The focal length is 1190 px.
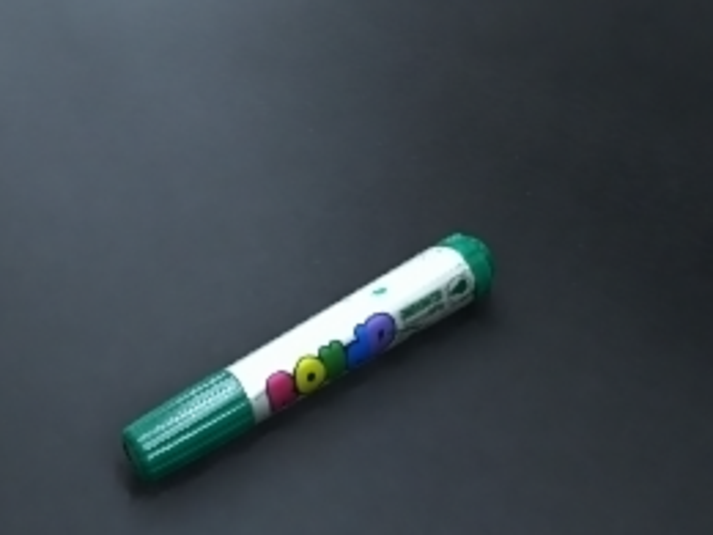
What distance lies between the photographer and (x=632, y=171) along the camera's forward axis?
0.41m

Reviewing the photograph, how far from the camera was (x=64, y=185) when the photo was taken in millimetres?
418

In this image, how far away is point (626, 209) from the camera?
38.9 cm

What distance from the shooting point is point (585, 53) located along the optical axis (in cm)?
46.8

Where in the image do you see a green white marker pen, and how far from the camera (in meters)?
[294,377], 0.318 meters

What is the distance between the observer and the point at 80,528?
11.81 inches

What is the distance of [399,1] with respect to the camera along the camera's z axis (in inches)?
20.22

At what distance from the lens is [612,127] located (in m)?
0.43

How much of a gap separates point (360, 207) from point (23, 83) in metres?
0.17

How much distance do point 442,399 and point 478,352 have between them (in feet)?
0.07

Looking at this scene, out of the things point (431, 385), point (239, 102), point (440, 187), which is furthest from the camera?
point (239, 102)

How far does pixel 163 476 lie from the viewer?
30.6cm

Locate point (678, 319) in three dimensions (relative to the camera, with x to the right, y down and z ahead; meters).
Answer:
(0.090, 0.014, 0.348)

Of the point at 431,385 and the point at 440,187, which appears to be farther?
the point at 440,187

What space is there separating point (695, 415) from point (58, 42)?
315mm

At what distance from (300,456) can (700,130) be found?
19.7 cm

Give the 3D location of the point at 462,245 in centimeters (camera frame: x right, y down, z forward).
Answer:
(3.0, -0.7, 34.7)

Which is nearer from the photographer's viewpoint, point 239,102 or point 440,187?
point 440,187
